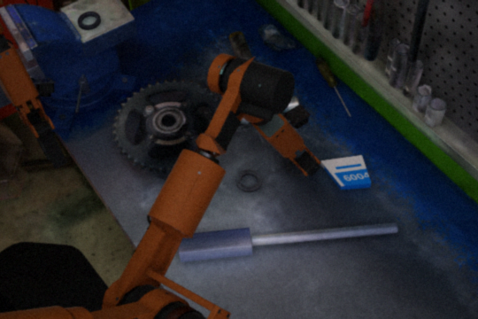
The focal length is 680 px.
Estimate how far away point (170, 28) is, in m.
1.369
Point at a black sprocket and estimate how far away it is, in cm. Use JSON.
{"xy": [165, 145], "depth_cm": 111.3}
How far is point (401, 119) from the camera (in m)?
1.146
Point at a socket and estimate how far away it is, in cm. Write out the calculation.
Location: (435, 107)
Opposite edges: (430, 126), (439, 98)
Apparent size = √((439 - 430)² + (126 - 98)²) = 29 px
Actual size ≈ 4.4 cm
Distance = focal length × actual size / apparent size = 680 × 4.4 / 29 = 103.2 cm
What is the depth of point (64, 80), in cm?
123.4
